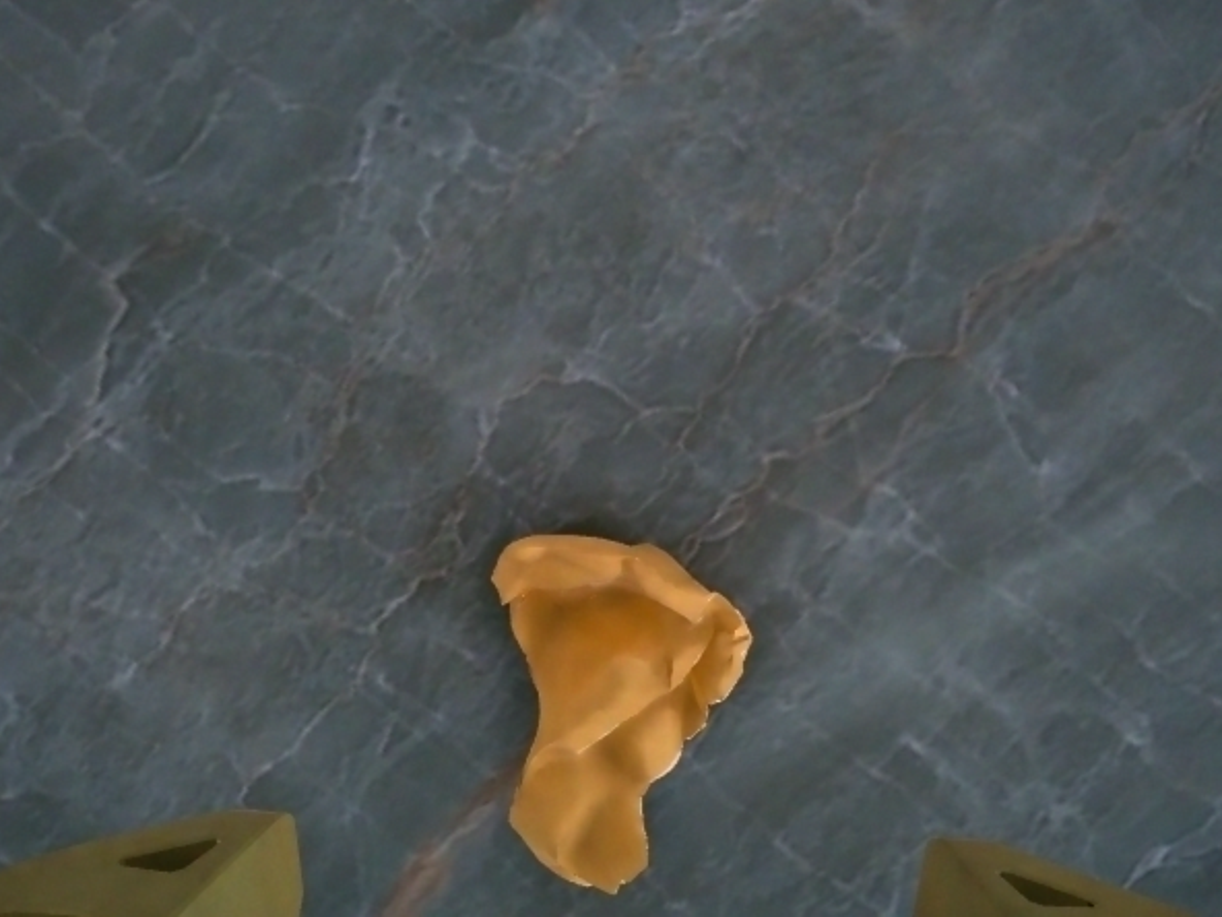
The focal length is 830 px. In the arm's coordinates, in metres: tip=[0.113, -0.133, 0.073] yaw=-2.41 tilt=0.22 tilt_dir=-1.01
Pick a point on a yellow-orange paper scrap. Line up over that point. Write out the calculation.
Yellow-orange paper scrap: at (612, 701)
Where the gripper would land: (616, 732)
Gap right in the image ~ -0.001 m
Gap up in the image ~ 0.006 m
Image right, in the arm's axes = (cos(yaw), sin(yaw)) = (cos(-2.41), sin(-2.41)) = (-0.744, -0.668)
Image up, in the arm's axes = (-sin(yaw), cos(yaw)) = (0.668, -0.744)
Move = gap right * image right + gap up * image up = -0.001 * (-0.744, -0.668) + 0.006 * (0.668, -0.744) = (0.005, -0.004) m
Target = tip + move = (0.113, -0.133) + (0.005, -0.004) = (0.118, -0.137) m
Length of the move = sqrt(0.005**2 + (-0.004)**2) = 0.006 m
Lined up before the move (within 0.02 m)? 0.006 < 0.02, so yes
